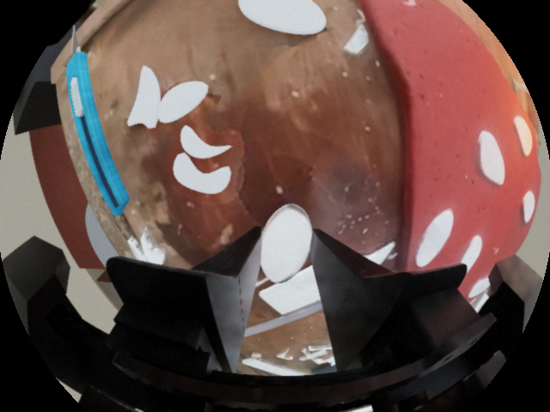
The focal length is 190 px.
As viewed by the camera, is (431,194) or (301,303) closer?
(431,194)

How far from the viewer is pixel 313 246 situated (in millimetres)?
99

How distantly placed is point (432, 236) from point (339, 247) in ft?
0.278

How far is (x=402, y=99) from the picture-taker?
3.21 inches

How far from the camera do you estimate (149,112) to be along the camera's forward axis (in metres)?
0.087

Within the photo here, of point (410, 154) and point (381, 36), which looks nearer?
point (381, 36)

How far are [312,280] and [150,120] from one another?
151 millimetres

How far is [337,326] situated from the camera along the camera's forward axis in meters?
0.063

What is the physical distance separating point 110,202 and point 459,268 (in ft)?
0.613

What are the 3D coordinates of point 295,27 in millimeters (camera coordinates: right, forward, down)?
(10, 68, -91)

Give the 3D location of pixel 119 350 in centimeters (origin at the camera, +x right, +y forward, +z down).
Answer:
(-3.8, 2.6, 3.5)

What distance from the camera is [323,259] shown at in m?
0.083

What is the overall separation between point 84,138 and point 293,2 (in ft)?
0.532

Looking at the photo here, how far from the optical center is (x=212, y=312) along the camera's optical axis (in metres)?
0.035

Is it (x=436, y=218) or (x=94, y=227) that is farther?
(x=94, y=227)

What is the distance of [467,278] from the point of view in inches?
4.86

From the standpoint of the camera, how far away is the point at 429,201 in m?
0.094
